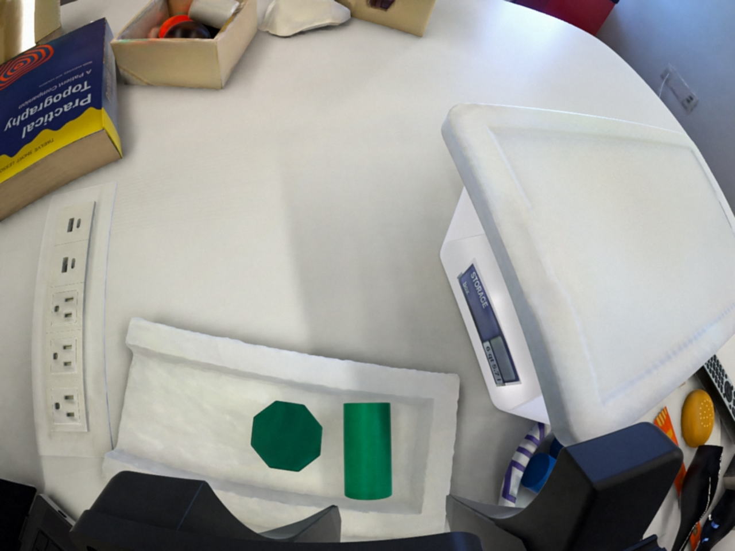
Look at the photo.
<question>Tell me whether the jaws would still fall short of the green block at (x=291, y=438) once pushed 80mm along their axis.</question>
<answer>Nope.</answer>
<question>What's the left-right separation from the fingertips to the green block at (x=291, y=438)? Reply in plain English.</question>
<answer>51mm left, more or less.</answer>
<question>Give the depth of the green cylinder at (x=363, y=434) relative to the camera. Reply in plain English.</question>
<answer>The depth is 195mm.</answer>
<question>Say the depth of the surface at (x=341, y=289). Reply in plain English.</question>
<answer>About 266mm from the camera.</answer>
<question>In the left-right direction, how far is the surface at (x=341, y=289) from the fingers? Reply in plain English.</question>
<answer>28mm left.</answer>
<question>how far left-right is the surface at (x=130, y=266) relative to the hand
Reply in plain English.</question>
<answer>My estimate is 194mm left.</answer>
